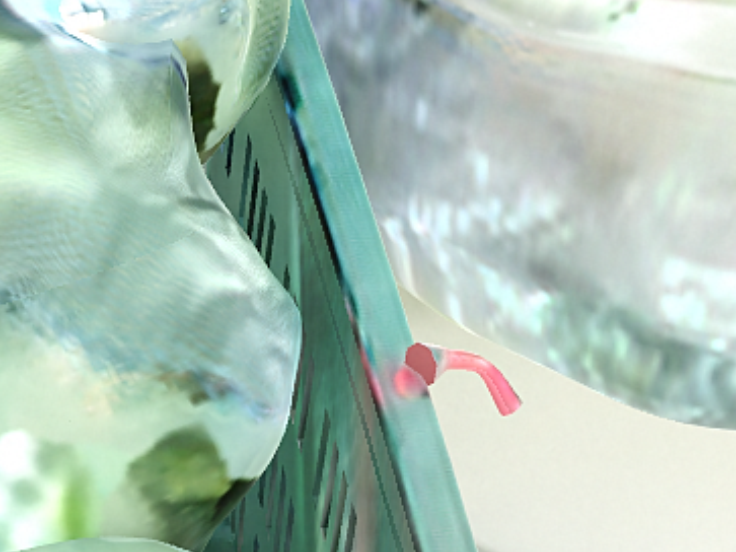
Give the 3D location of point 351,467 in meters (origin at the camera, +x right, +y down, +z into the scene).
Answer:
(-0.004, 0.050, 1.211)

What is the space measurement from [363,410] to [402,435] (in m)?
0.027

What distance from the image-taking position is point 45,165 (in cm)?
120.7

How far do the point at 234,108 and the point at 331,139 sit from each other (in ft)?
0.093

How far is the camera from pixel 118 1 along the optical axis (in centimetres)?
125.7

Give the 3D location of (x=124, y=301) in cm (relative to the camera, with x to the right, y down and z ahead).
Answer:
(-6.2, 0.6, 119.4)

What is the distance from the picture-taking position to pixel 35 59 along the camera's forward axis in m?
1.229

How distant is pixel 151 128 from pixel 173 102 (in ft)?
0.046

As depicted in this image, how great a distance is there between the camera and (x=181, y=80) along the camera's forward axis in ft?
4.133

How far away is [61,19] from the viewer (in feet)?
4.109

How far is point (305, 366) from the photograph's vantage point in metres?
1.275

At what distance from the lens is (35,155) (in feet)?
3.965

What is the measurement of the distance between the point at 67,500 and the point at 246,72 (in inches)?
6.86

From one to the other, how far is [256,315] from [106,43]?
0.291ft

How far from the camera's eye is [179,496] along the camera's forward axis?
118.8 cm

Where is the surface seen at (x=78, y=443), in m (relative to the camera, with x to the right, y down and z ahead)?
(-0.073, 0.042, 1.177)

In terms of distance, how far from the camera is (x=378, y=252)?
124.5cm
